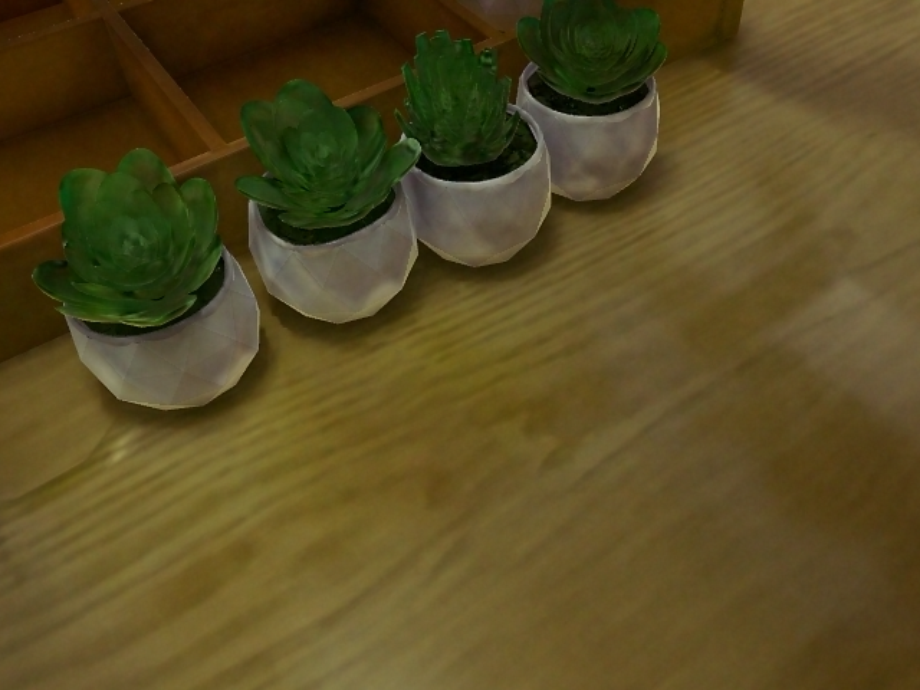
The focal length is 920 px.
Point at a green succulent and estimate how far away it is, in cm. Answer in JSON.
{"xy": [177, 295], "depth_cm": 30.9}
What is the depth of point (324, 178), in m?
0.330
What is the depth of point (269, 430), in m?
0.328
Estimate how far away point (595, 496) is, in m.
0.306
